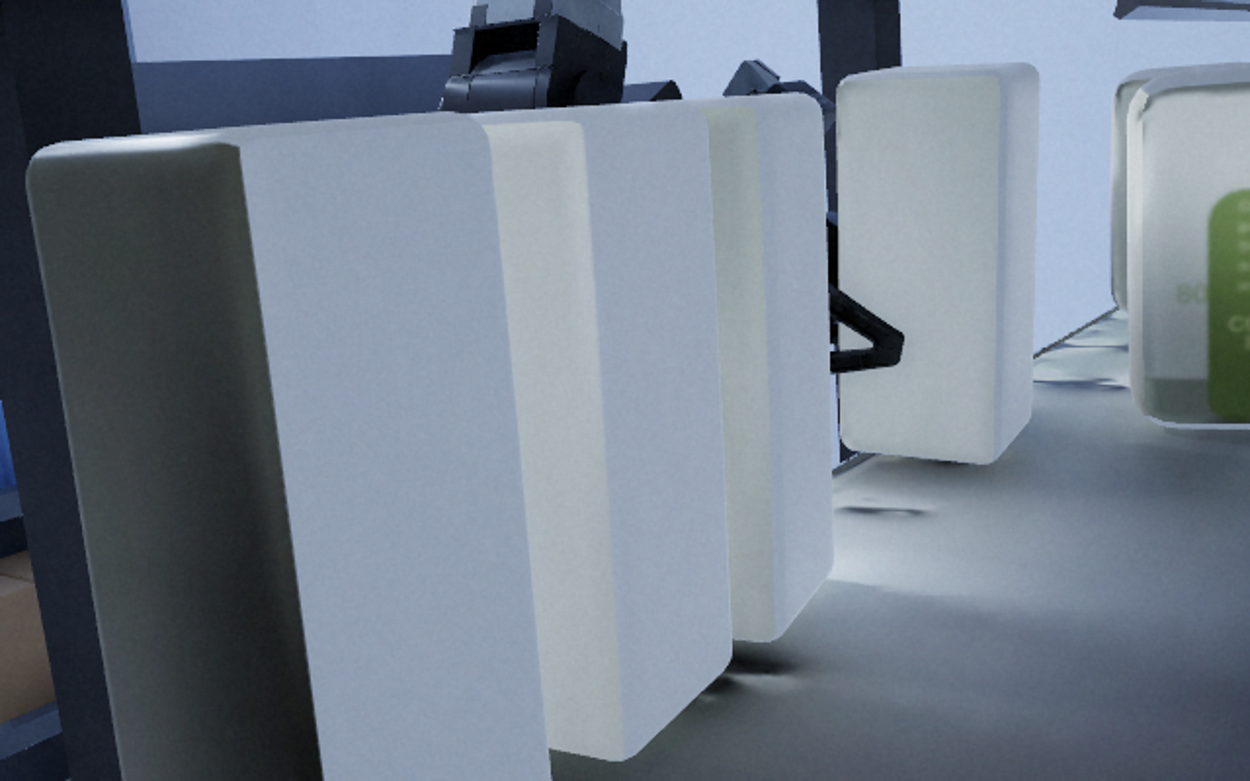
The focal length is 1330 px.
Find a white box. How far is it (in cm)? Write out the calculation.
Position in the image: (973, 186)
Endpoints: (938, 64), (938, 458)
Size in pixels = 458 − 64 = 394 px
True size ≈ 16.7 cm
Distance = focal length × true size ÷ size in pixels = 1330 × 16.7 ÷ 394 = 56.4 cm
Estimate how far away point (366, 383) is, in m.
0.255
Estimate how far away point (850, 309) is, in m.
0.575
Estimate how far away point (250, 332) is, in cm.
23.7
